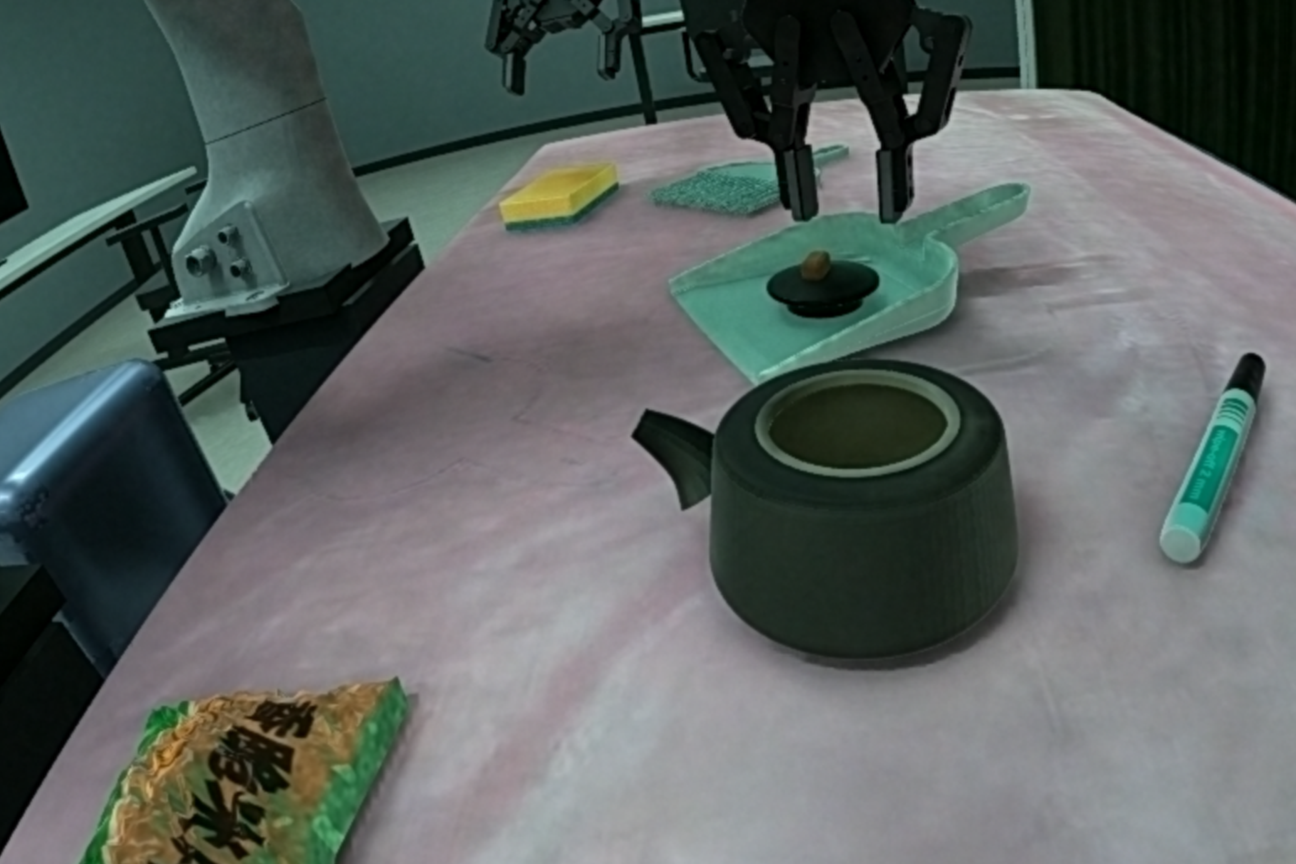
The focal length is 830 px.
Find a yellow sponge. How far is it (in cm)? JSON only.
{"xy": [553, 199], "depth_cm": 64.2}
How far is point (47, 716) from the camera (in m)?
0.31
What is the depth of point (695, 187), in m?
0.65
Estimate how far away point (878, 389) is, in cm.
27.1
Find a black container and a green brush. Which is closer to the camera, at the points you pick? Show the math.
Black container: at (806, 533), depth ≈ 21.1 cm
Green brush: at (723, 184), depth ≈ 64.4 cm
Depths: 21.1 < 64.4
Closer: black container
